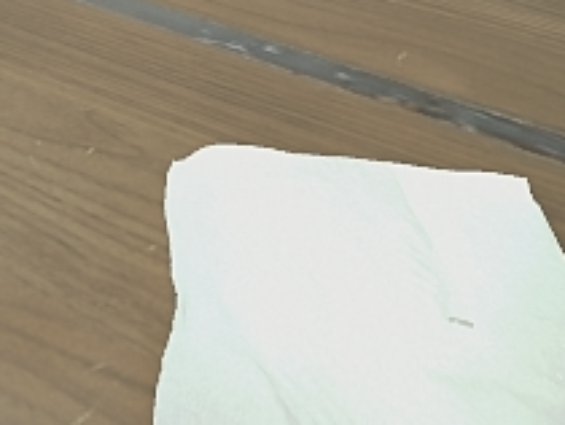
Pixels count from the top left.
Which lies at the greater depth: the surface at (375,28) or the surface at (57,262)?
surface at (375,28)
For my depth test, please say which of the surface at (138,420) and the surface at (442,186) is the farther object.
surface at (442,186)
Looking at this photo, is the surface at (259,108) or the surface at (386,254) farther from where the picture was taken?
surface at (259,108)
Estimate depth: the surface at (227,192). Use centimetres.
22.5
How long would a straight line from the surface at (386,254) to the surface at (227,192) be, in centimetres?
6.0
